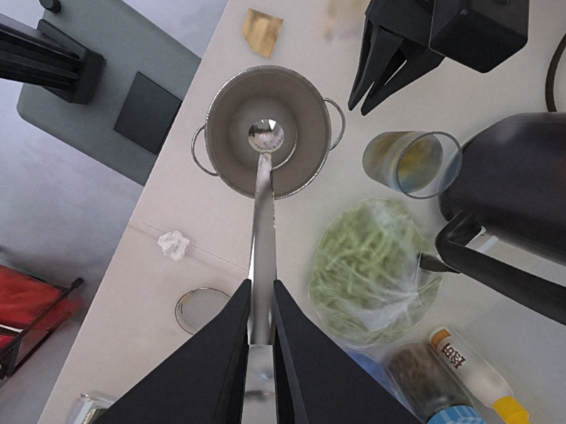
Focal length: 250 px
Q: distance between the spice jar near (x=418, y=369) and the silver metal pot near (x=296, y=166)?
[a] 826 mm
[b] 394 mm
b
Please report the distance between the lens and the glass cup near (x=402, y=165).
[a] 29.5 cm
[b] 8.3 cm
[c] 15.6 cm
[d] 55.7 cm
a
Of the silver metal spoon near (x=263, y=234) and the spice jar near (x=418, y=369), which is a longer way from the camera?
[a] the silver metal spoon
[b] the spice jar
b
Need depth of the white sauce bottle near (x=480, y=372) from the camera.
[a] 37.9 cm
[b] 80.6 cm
a
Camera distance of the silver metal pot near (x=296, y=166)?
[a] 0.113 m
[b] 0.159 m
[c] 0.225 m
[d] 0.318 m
d
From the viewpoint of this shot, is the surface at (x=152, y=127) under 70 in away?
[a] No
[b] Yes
b
